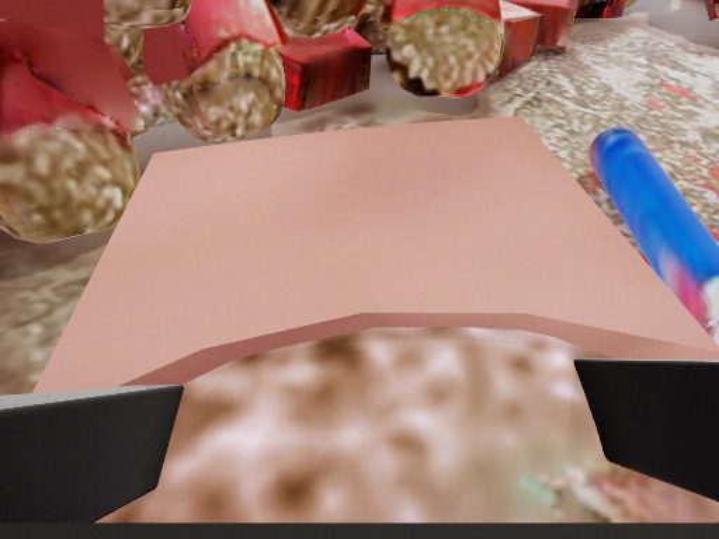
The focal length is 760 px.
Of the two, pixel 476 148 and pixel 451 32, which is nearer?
pixel 476 148

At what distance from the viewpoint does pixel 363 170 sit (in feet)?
0.346

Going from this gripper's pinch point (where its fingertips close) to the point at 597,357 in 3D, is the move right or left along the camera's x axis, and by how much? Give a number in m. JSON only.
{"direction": "right", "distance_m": 0.024}

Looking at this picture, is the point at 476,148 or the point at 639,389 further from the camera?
the point at 476,148

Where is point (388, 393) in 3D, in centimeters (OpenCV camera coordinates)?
(0.3, 1.3, 7.9)

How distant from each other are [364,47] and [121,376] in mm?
403

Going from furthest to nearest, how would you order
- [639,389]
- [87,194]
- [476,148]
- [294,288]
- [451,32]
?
[451,32]
[87,194]
[476,148]
[294,288]
[639,389]

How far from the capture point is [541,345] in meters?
0.084

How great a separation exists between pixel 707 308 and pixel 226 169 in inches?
9.57

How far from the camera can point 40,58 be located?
31.2cm

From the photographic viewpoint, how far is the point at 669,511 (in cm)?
7.1

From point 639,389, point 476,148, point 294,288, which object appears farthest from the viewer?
point 476,148

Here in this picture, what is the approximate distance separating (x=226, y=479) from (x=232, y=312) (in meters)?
0.020

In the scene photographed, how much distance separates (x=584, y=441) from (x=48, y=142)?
0.287 metres

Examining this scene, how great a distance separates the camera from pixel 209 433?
0.254 feet

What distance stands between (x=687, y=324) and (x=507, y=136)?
0.041m

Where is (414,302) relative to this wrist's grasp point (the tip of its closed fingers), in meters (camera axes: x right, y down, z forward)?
(0.004, -0.016, -0.018)

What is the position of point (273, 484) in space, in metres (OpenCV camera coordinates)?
(-0.008, 0.021, 0.072)

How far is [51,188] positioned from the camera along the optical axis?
1.013ft

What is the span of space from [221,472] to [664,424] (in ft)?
0.134

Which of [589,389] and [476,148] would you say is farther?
[476,148]

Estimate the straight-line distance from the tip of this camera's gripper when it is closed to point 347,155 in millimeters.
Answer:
37

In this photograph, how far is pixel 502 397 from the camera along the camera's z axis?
0.078 metres

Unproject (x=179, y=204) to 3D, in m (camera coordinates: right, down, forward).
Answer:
(-0.025, -0.009, 0.103)

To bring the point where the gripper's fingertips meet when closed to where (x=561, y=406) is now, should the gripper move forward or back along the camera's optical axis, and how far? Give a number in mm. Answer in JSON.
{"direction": "back", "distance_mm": 26}

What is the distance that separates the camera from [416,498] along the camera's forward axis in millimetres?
71

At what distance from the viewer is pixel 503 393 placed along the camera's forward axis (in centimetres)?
7.9
